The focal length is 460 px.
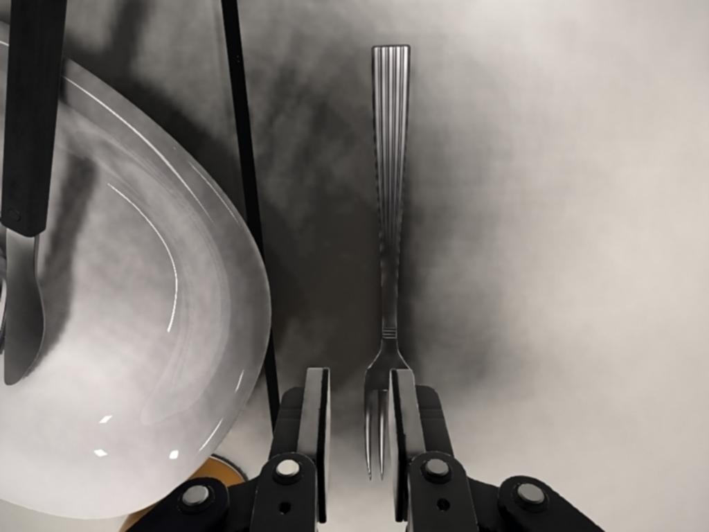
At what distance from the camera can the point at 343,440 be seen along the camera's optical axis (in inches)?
9.54

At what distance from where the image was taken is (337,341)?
21.9 centimetres

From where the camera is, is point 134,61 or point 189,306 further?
point 189,306

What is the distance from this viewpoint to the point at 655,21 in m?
0.157

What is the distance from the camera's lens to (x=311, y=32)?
16.8 centimetres

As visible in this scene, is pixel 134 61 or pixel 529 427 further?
pixel 529 427

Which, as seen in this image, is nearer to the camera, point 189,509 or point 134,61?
point 189,509

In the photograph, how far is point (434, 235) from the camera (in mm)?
194

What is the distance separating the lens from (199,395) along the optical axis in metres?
0.202

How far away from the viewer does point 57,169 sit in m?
0.196

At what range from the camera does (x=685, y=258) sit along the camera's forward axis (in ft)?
0.615

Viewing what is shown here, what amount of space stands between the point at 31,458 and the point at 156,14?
0.704 ft

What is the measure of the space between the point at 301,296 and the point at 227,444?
10.3cm

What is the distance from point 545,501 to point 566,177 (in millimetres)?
128

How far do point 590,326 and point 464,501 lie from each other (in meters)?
0.139

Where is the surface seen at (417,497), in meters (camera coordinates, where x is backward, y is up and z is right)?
(-0.094, -0.047, 0.013)

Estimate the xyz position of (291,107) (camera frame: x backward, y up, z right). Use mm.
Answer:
(-179, 62, -25)
